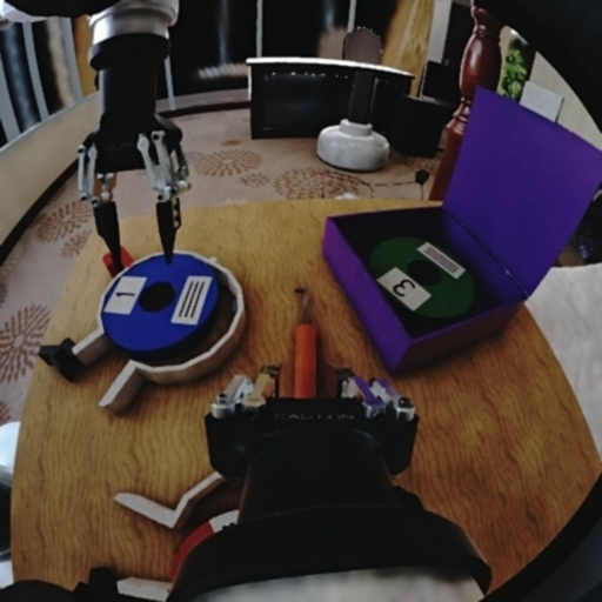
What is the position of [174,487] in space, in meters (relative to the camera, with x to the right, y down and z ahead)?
(-0.096, 0.141, 0.178)

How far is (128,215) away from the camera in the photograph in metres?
1.585

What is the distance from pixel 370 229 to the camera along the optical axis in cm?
34.4

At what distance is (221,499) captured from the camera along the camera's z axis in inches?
6.96

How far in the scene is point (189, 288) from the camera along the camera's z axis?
0.279 m

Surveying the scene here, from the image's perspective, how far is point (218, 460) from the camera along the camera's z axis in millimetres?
107

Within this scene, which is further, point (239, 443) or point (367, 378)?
point (367, 378)

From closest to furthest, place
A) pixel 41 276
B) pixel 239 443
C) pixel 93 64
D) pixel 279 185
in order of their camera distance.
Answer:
pixel 239 443
pixel 93 64
pixel 41 276
pixel 279 185

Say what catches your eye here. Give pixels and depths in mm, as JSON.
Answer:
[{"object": "blue reel", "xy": [189, 314], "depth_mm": 258}, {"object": "case", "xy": [526, 185], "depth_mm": 218}, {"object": "white open ring", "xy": [176, 522], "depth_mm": 145}, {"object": "pick", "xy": [306, 345], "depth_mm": 250}, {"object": "white collar", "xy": [121, 394], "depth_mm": 205}]

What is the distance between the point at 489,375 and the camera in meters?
0.250

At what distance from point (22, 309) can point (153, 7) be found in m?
1.684

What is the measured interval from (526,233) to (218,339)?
0.330 m

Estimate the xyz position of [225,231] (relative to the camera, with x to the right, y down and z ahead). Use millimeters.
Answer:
(-102, -94, 378)

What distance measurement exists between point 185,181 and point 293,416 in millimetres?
198

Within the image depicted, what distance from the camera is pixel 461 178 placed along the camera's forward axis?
304mm

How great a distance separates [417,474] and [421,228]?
1.000 feet

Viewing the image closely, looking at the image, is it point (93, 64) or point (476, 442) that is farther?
point (476, 442)

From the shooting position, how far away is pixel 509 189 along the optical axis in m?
0.241
